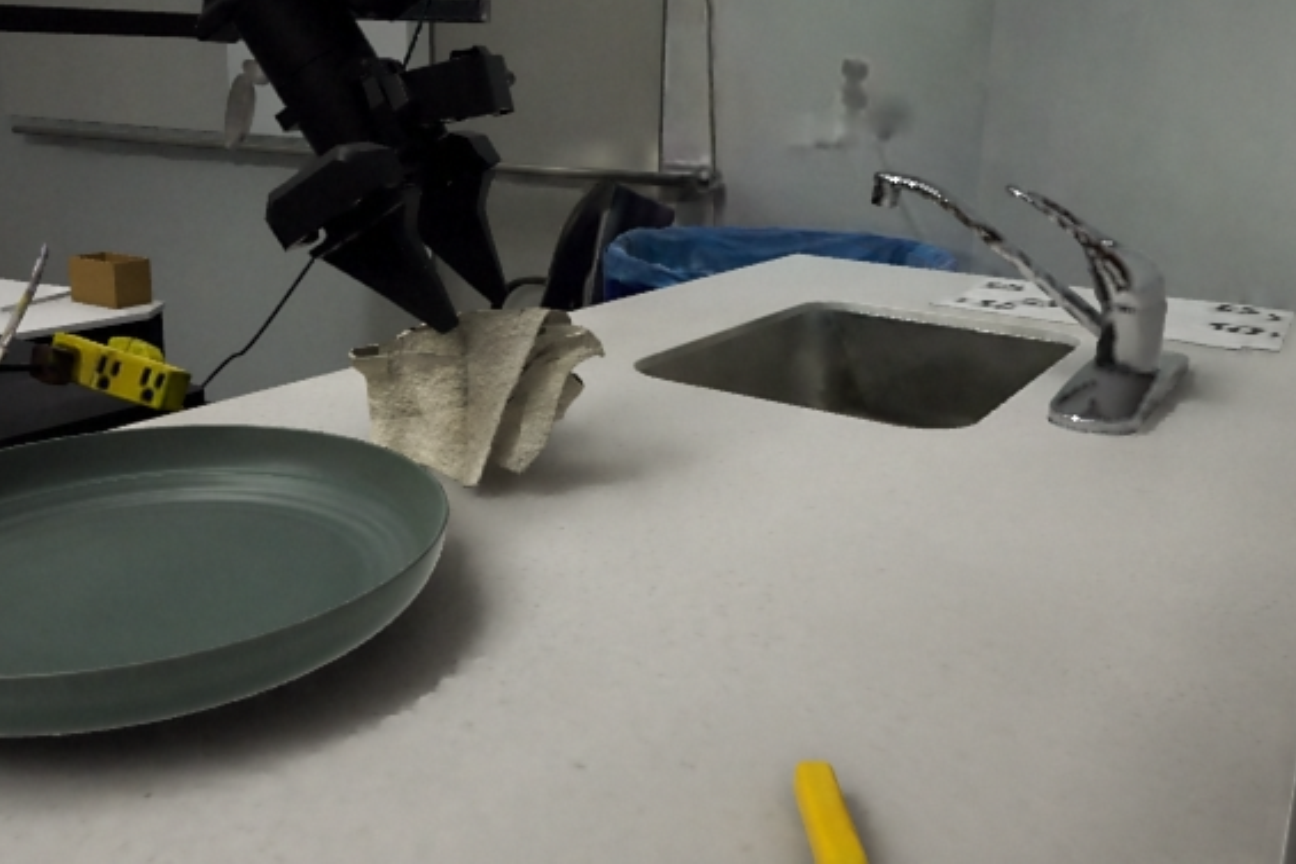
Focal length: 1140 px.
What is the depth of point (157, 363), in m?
0.811
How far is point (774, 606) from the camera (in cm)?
48.1
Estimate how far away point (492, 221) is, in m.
2.515
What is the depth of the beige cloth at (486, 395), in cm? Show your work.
True span ≈ 9.1 cm
Edge pixels: (463, 311), (507, 469)
Span in pixels = √((507 - 463)² + (469 - 311)²) = 164 px
Depth = focal length × true span / span in pixels = 1140 × 9.1 / 164 = 63.3 cm
